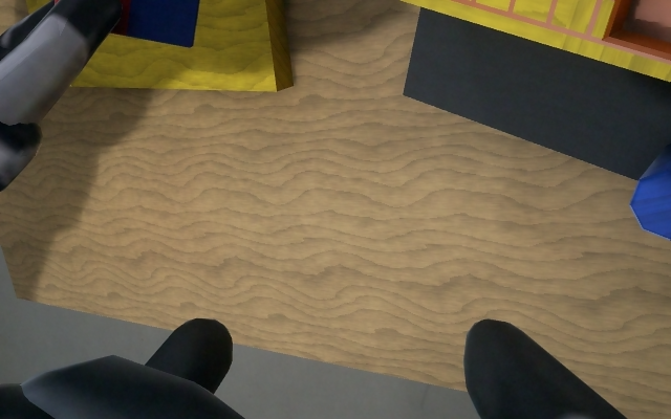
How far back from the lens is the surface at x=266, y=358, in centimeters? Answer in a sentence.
Measured from the camera, the surface at x=266, y=358 is 155.6 cm away.
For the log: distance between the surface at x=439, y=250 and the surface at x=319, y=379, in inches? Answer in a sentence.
The straight-line distance between the surface at x=439, y=250 and the surface at x=319, y=379 is 48.5 in.
